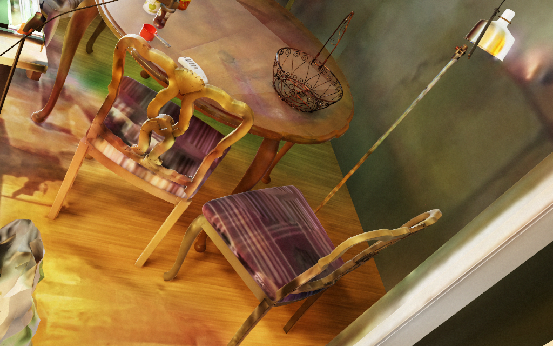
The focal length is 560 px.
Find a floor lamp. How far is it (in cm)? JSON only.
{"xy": [487, 30], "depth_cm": 245.1}
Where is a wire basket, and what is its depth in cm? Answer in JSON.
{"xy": [335, 101], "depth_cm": 210.8}
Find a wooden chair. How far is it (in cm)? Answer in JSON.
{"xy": [133, 151], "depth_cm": 188.4}
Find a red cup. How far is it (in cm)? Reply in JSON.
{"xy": [146, 30], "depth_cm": 188.1}
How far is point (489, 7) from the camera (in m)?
2.83
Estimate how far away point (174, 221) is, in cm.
206.3
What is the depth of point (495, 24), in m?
2.47
